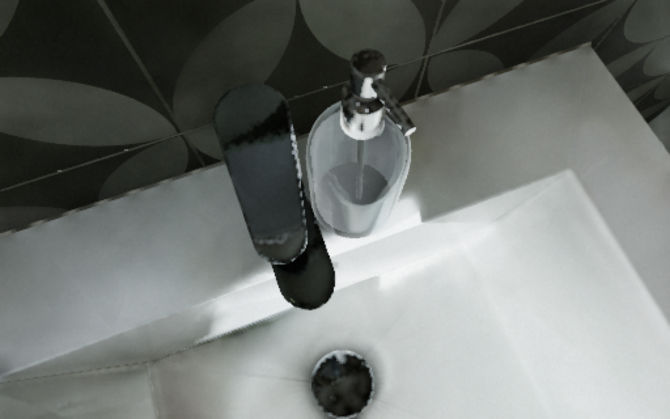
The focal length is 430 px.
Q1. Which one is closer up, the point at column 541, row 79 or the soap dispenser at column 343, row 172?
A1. the soap dispenser at column 343, row 172

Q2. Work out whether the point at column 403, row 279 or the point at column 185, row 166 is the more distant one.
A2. the point at column 403, row 279

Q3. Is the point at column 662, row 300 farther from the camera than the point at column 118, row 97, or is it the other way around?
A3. the point at column 662, row 300

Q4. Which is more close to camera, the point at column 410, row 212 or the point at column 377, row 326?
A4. the point at column 410, row 212

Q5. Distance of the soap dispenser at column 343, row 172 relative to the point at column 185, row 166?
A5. approximately 189 millimetres

